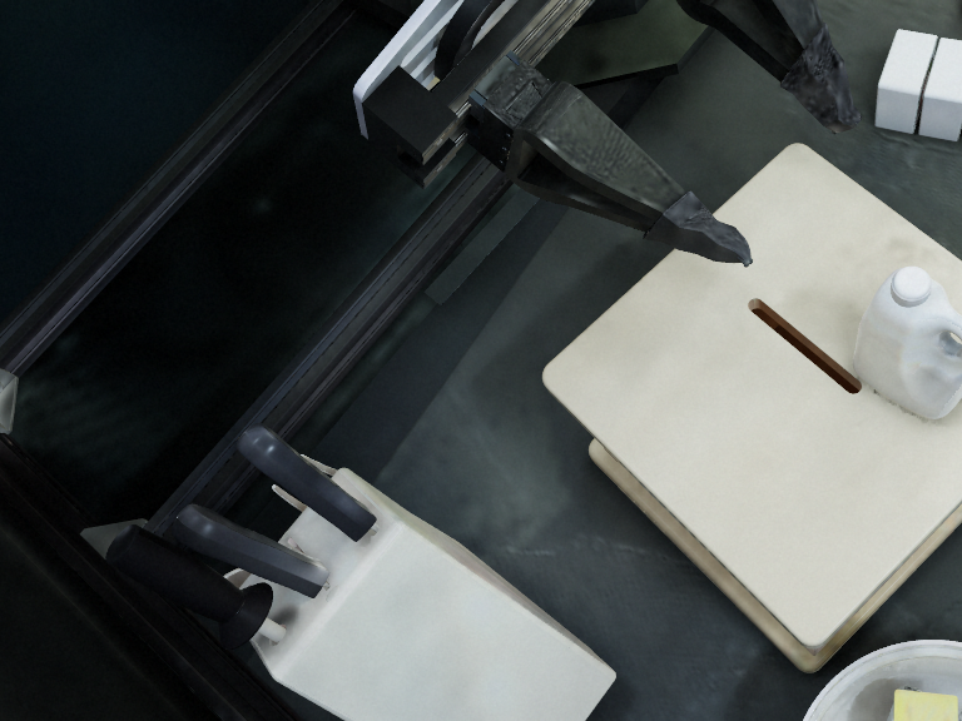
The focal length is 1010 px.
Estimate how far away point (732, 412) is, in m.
0.383
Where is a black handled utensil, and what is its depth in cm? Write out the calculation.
Position in the image: (165, 560)
Endpoints: (106, 553), (285, 633)
Apparent size = √((285 − 106)² + (633 − 553)²) = 196 px
Actual size ≈ 6.9 cm
Distance from the camera = focal length × actual size ÷ apparent size = 1010 × 6.9 ÷ 196 = 35.6 cm
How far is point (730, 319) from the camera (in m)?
0.397
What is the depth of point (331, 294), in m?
0.569
